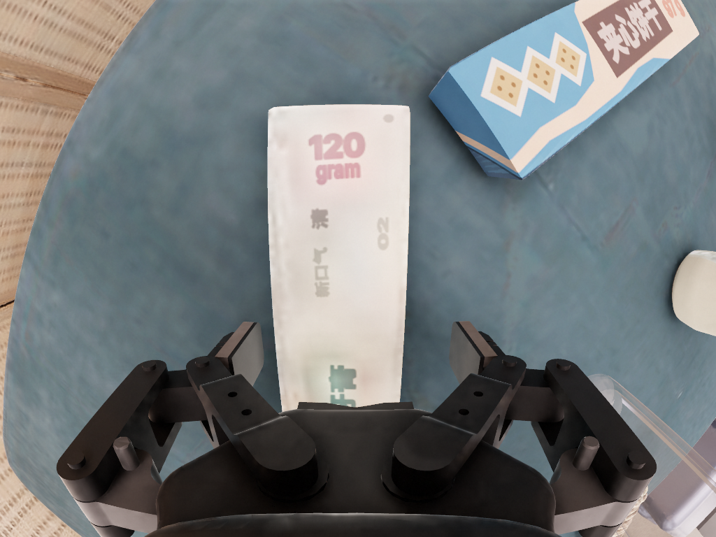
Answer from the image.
- gripper cam: up or down to line up with the surface at (512, 287)? Reply in plain English.
- Up, as the camera sees it.
- how far from the surface at (155, 268) are the gripper tips right now
Reply in plain English.
- Something like 129 millimetres.
- Tell me how much farther the gripper must advance to line up with the surface at (293, 33). Reply in plain English.
- About 35 millimetres along the axis.
- Which way, and how far, should the hand shift sideways to be centered on the surface at (512, 287)? Reply in plain English.
- Probably 91 millimetres right.
- How far to the left or right of where the gripper is pointing is the surface at (293, 33)? Reply in plain English.
- Should be 35 millimetres left.
- What forward distance along the approach axis separates the fingertips from the surface at (512, 287)? Reply in plain English.
- Approx. 35 millimetres.
